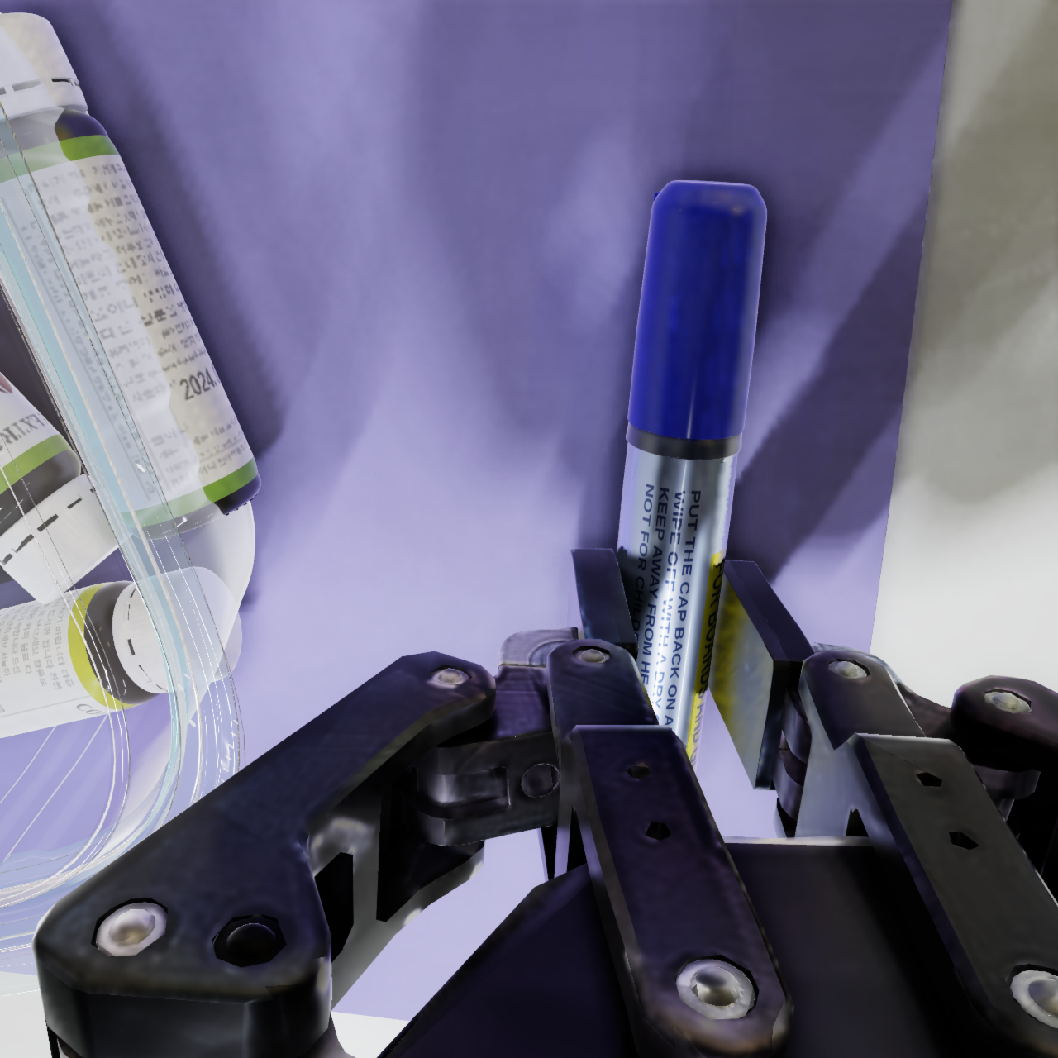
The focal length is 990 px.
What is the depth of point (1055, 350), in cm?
15.8
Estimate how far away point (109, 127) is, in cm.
16.2
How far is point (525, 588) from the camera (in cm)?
18.4
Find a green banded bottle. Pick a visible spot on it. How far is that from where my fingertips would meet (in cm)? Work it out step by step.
Where the fingertips would meet: pixel (657, 605), depth ≈ 17.3 cm
Green banded bottle: pixel (143, 259), depth ≈ 15.1 cm
Forward = object depth − fingertip depth = 15.1 − 17.3 = -2.2 cm
Right of the fingertips ≈ -8.1 cm
Down from the fingertips ≈ -5.4 cm
Total distance = √(forward² + right² + down²) = √((-2.2)² + (-8.1)² + (-5.4)²) = 10.0 cm
